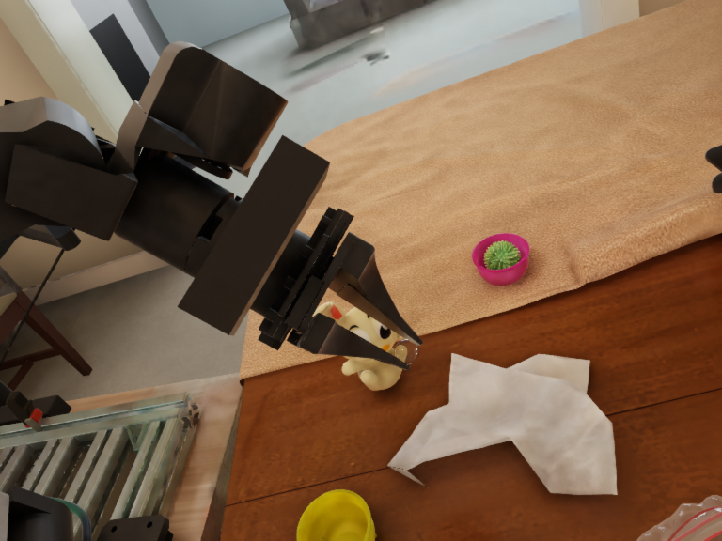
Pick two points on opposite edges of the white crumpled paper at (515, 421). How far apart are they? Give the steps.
True size: about 15.7 cm
Endpoints: (423, 417), (612, 427)
Size in pixels = sqrt((612 - 423)^2 + (427 - 417)^2) = 189 px
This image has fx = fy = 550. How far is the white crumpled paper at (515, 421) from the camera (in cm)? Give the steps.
Distance from the camera = focal length * true size / size in pixels = 550 * 15.7 / 189 = 45.7 cm
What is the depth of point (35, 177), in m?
0.259
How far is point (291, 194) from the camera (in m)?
0.247
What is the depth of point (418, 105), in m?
1.035
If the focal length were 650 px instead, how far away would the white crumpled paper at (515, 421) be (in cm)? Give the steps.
Distance from the camera = focal length * true size / size in pixels = 650 * 15.7 / 189 = 54.0 cm
